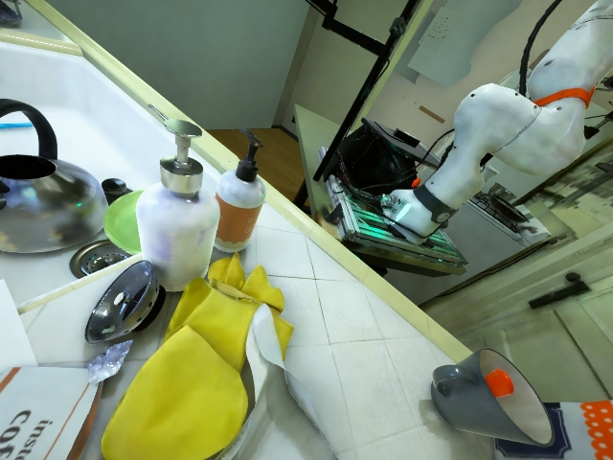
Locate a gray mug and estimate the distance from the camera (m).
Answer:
[466,404], 0.263 m

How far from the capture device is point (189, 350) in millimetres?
186

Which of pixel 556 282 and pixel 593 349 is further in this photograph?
pixel 556 282

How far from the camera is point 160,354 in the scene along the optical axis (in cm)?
18.1

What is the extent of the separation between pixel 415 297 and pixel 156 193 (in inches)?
77.46

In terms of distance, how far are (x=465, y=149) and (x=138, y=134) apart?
852 mm

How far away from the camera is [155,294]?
20.6cm

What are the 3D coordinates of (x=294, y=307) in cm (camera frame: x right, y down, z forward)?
(-1.9, 12.1, 32.1)

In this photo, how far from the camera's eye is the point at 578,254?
3.294ft

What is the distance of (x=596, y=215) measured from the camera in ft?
3.56

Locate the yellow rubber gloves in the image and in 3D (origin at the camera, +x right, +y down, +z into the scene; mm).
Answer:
(212, 333), at (-100, 110, 218)

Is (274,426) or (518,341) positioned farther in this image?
(518,341)

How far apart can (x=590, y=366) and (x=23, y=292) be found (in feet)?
5.49

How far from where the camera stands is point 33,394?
0.530 ft

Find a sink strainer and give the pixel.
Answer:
[138,316]

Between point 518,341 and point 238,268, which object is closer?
point 238,268

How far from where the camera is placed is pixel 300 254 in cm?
40.4

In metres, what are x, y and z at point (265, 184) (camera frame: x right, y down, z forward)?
(-0.100, -0.111, 0.501)

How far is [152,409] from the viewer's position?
0.16m

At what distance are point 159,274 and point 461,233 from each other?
65.26 inches
